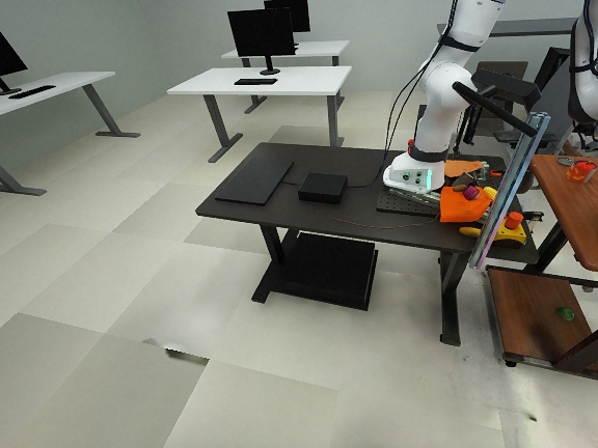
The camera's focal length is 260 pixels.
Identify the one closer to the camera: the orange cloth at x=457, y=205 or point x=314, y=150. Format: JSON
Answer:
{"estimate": "orange cloth at x=457, y=205"}
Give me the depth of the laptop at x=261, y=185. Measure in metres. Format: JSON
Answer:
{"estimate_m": 1.150}
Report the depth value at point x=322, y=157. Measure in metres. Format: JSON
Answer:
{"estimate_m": 1.289}
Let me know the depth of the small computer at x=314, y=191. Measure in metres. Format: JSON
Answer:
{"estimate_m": 1.008}
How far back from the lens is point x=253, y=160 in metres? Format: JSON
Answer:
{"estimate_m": 1.320}
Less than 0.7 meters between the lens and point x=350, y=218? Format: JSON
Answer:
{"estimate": false}
